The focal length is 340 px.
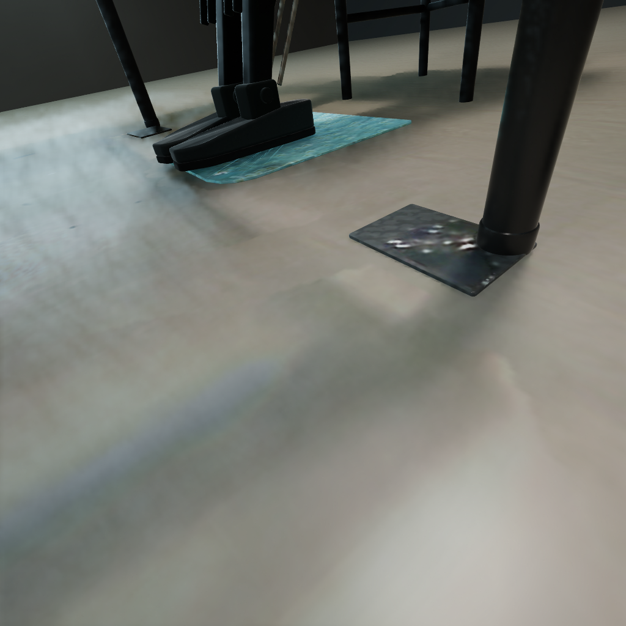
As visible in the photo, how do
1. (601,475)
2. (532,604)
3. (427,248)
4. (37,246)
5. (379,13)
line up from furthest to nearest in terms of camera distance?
1. (379,13)
2. (37,246)
3. (427,248)
4. (601,475)
5. (532,604)

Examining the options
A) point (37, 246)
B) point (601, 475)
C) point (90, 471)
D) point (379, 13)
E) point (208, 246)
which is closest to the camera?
point (601, 475)

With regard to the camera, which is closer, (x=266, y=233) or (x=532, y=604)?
(x=532, y=604)

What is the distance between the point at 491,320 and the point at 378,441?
114 mm

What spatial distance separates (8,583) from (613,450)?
0.864ft

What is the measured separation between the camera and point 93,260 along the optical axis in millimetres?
376

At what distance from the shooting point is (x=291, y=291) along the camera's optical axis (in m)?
0.277

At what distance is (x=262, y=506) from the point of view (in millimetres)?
152

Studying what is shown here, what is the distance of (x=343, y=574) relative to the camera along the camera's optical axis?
12.9 centimetres

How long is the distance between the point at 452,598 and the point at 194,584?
3.78 inches

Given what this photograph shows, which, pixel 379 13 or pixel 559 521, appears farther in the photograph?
pixel 379 13

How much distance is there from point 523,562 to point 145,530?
153 millimetres

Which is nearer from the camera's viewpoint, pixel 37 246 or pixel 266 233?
pixel 266 233

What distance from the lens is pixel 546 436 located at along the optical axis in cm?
15.9

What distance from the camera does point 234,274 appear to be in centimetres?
31.0

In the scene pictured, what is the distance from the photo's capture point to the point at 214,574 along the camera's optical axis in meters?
0.135

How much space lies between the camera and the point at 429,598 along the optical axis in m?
0.121

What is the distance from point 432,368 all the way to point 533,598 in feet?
0.341

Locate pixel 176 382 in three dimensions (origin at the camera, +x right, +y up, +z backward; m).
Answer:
(-0.086, -0.044, -0.217)

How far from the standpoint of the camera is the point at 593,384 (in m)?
0.176

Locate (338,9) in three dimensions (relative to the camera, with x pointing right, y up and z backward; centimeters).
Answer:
(6.2, 74.2, -83.9)

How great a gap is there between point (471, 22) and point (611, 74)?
35.3 centimetres

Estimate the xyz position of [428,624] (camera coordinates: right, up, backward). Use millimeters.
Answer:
(39, -105, -116)
